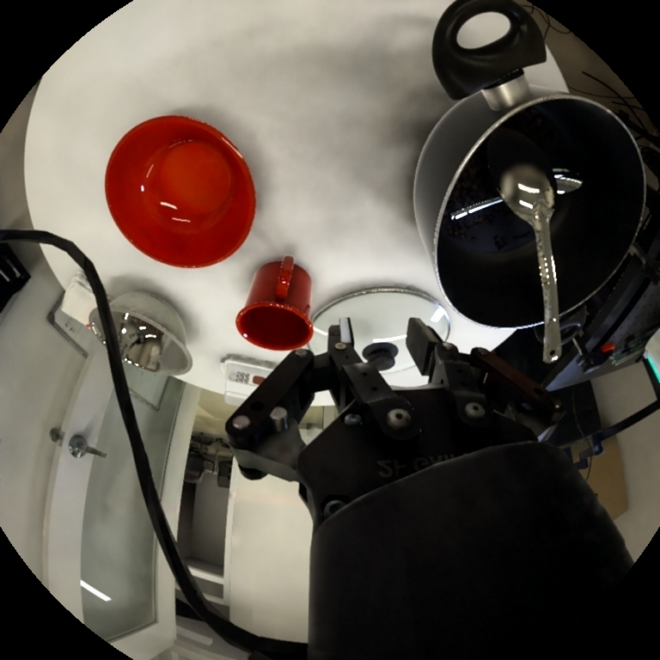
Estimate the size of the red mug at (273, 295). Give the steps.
Actual span ≈ 11.3 cm
Edges: (273, 261), (275, 350)
Span in pixels = √((275 − 273)² + (350 − 261)²) = 89 px
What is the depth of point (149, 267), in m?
0.319
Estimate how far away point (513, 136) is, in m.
0.152
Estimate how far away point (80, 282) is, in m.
0.306
